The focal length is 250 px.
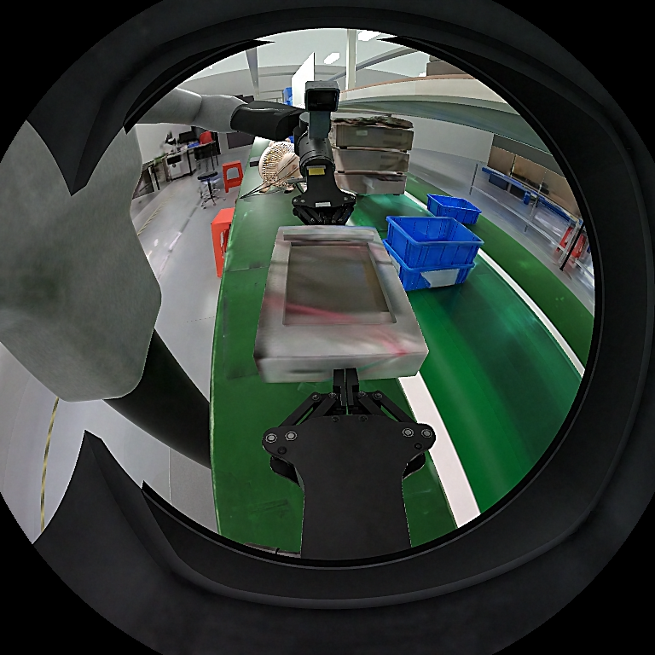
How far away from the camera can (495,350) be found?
426mm

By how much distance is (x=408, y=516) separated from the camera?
0.809ft

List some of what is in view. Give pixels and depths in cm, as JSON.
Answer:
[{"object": "gray box", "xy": [304, 339], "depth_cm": 17.3}, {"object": "blue plastic bin", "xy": [412, 245], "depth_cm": 45.8}]

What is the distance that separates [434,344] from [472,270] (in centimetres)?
32.7

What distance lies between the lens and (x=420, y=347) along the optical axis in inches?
6.74

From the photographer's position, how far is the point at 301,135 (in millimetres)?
364

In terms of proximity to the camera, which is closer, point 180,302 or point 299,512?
point 299,512

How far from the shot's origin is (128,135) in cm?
14.3

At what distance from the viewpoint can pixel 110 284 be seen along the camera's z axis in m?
0.167

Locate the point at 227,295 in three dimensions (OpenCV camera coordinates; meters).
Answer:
(-0.221, -0.071, 0.525)

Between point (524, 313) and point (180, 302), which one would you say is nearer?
point (524, 313)

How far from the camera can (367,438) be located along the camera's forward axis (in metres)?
0.117

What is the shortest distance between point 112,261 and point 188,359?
1.310 metres

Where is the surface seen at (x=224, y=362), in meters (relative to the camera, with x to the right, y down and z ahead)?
(-0.177, 0.059, 0.408)

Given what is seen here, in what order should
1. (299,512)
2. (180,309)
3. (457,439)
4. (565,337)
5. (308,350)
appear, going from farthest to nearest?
(180,309) > (565,337) > (457,439) > (299,512) > (308,350)

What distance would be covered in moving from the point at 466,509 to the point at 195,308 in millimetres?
1789

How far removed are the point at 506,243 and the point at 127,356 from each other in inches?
43.24

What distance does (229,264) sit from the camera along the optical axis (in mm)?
608
